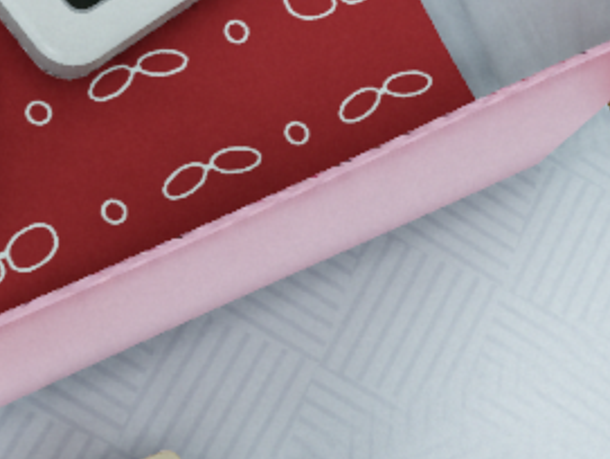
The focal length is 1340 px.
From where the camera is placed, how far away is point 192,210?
356 mm

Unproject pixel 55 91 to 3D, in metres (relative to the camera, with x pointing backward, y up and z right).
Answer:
(-0.358, 0.037, -0.067)

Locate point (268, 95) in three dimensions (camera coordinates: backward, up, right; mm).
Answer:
(-373, 37, -10)

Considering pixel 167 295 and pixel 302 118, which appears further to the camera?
pixel 302 118

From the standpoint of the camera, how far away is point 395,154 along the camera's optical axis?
28.3 cm

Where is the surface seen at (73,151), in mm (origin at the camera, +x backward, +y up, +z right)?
(-354, 20, -61)

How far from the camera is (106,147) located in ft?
1.17

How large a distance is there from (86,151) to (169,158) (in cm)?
2.2

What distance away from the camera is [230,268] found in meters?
0.32

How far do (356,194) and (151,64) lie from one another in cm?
8.5

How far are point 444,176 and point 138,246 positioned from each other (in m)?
0.08

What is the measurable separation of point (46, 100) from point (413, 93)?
10.3 cm

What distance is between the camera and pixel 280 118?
14.61 inches

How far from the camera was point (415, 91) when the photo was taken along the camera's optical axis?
1.259 ft

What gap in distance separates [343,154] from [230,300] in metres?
0.05

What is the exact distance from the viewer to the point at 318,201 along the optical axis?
294 millimetres

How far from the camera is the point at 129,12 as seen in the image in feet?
1.16

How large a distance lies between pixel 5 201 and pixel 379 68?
0.369 ft

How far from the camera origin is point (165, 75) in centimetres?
36.7
